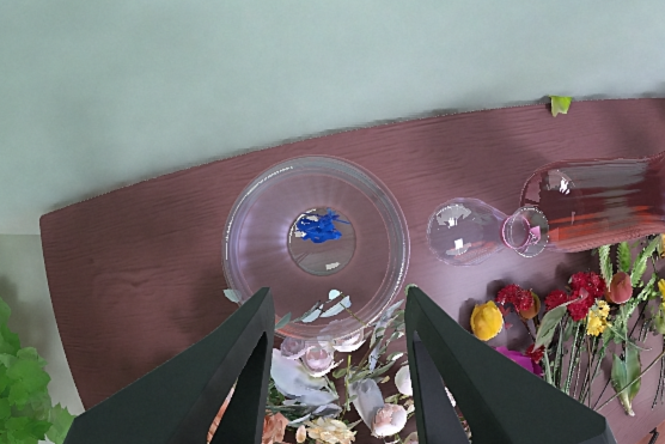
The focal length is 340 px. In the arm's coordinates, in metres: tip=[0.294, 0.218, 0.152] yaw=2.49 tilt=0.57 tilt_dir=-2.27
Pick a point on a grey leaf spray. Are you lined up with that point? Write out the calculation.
Grey leaf spray: pixel (294, 373)
Where the gripper would land: (332, 255)
Gap right in the picture: about -0.026 m
Gap up in the picture: about -0.070 m
Picture right, in the arm's axes = (cos(yaw), sin(yaw)) = (cos(2.49), sin(2.49)) = (-0.795, 0.606)
Picture up, in the arm's axes = (-sin(yaw), cos(yaw)) = (-0.606, -0.795)
Move = gap right * picture right + gap up * picture up = -0.026 * (-0.795, 0.606) + (-0.070) * (-0.606, -0.795) = (0.063, 0.040) m
Target = tip + move = (0.294, 0.218) + (0.063, 0.040) = (0.357, 0.258) m
Distance to move = sqrt(0.063^2 + 0.040^2) = 0.075 m
Lined up (within 0.02 m)? 0.075 >= 0.02, so no
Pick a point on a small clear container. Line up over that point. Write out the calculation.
Small clear container: pixel (469, 236)
Where the gripper would land: (332, 255)
Gap right in the picture: about 0.110 m
Gap up in the picture: about 0.019 m
Picture right, in the arm's axes = (cos(yaw), sin(yaw)) = (cos(2.49), sin(2.49)) = (-0.795, 0.606)
Picture up, in the arm's axes = (-sin(yaw), cos(yaw)) = (-0.606, -0.795)
Move = gap right * picture right + gap up * picture up = 0.110 * (-0.795, 0.606) + 0.019 * (-0.606, -0.795) = (-0.099, 0.052) m
Target = tip + move = (0.294, 0.218) + (-0.099, 0.052) = (0.195, 0.270) m
Distance to move = sqrt((-0.099)^2 + 0.052^2) = 0.112 m
Lined up before the move (within 0.02 m)? 0.112 >= 0.02, so no
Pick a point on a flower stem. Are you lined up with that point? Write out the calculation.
Flower stem: pixel (541, 332)
Where the gripper would land: (332, 255)
Gap right in the picture: about 0.223 m
Gap up in the picture: about -0.088 m
Picture right, in the arm's axes = (cos(yaw), sin(yaw)) = (cos(2.49), sin(2.49)) = (-0.795, 0.606)
Picture up, in the arm's axes = (-sin(yaw), cos(yaw)) = (-0.606, -0.795)
Move = gap right * picture right + gap up * picture up = 0.223 * (-0.795, 0.606) + (-0.088) * (-0.606, -0.795) = (-0.124, 0.205) m
Target = tip + move = (0.294, 0.218) + (-0.124, 0.205) = (0.170, 0.423) m
Distance to move = sqrt((-0.124)^2 + 0.205^2) = 0.240 m
Lined up (within 0.02 m)? 0.240 >= 0.02, so no
